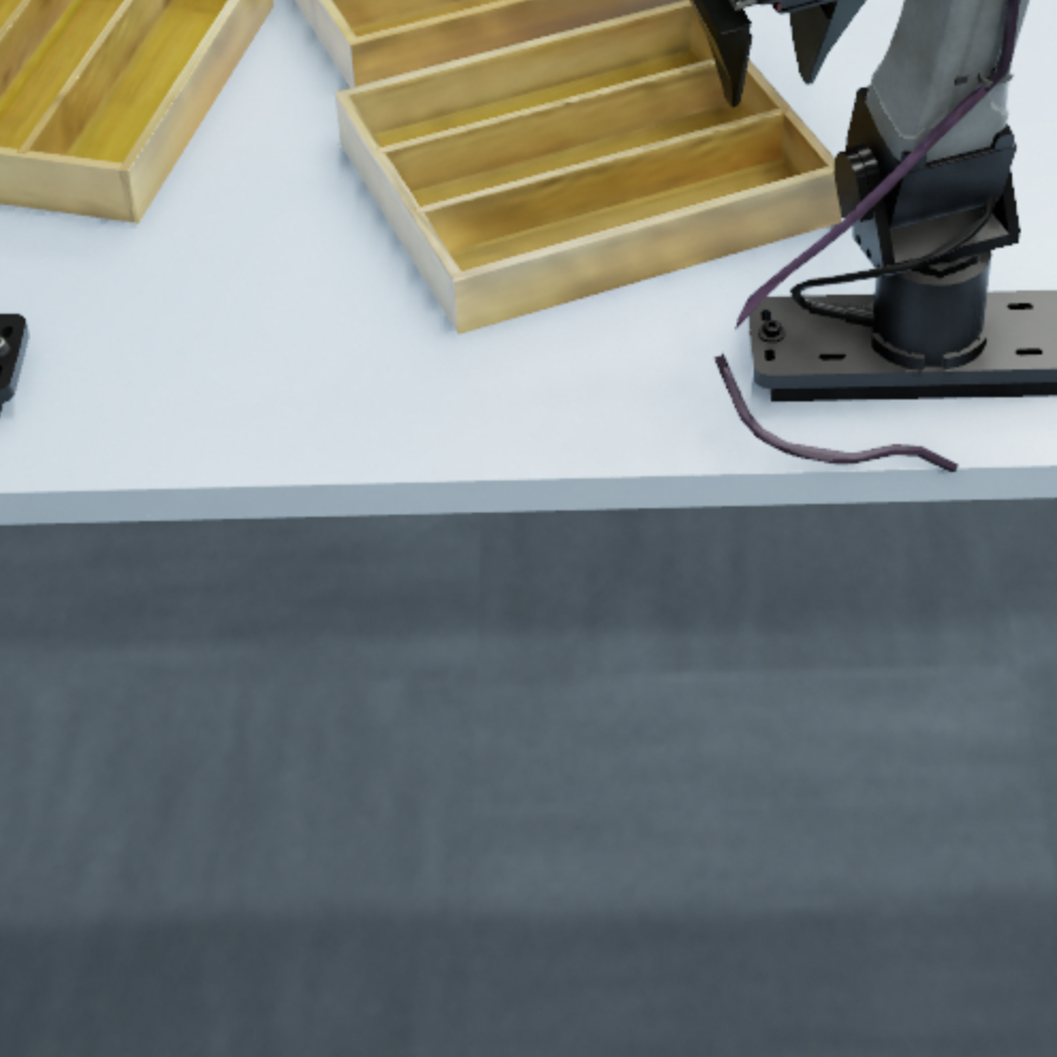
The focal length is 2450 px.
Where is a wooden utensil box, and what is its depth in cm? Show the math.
Location: (592, 156)
Edges: (386, 216), (783, 100)
Span in pixels = √((783 - 386)² + (216 - 100)²) = 414 px
True span ≈ 26.0 cm
Distance from the camera = focal length × true span / span in pixels = 2450 × 26.0 / 414 = 153.9 cm
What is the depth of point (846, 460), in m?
1.308
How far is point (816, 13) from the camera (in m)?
1.486
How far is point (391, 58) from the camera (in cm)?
160.1
